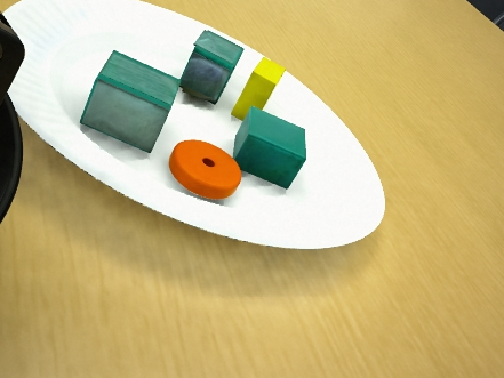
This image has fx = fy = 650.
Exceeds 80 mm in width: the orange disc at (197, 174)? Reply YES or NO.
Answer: NO
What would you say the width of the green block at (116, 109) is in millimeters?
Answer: 39
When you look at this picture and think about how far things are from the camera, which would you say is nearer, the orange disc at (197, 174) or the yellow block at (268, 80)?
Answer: orange disc
